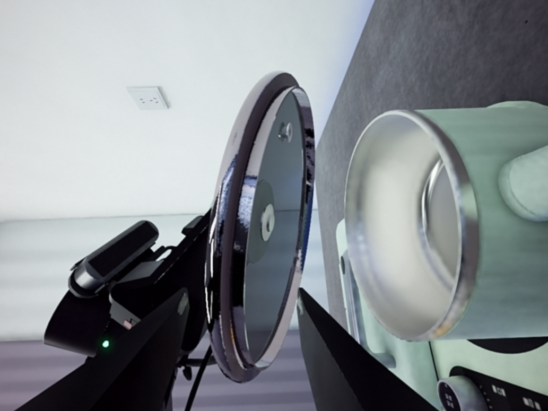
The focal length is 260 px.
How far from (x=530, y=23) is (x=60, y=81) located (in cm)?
85.9

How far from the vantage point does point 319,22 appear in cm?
53.6

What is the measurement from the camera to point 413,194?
27.4 centimetres

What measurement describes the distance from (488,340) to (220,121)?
0.791 m

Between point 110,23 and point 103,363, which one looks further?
point 110,23

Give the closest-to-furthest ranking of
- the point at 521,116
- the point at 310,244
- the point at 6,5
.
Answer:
the point at 521,116 < the point at 6,5 < the point at 310,244

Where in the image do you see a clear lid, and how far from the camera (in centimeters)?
[247,234], 7.9 centimeters

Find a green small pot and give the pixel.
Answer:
(506, 181)

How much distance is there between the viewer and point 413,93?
15.44 inches

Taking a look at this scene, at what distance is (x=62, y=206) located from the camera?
4.893 feet

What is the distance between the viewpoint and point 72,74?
1.982 ft

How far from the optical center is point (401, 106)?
16.73 inches

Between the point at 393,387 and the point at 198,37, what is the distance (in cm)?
65.5

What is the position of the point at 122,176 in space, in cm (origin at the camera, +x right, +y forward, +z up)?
(-70.0, 115.8, 13.3)

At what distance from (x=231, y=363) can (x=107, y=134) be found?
3.197ft

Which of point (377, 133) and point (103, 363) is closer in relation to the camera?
point (103, 363)

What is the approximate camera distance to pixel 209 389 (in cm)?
137.2

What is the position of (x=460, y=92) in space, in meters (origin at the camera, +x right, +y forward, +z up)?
(0.209, 0.306, 0.128)

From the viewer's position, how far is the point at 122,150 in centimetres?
94.4
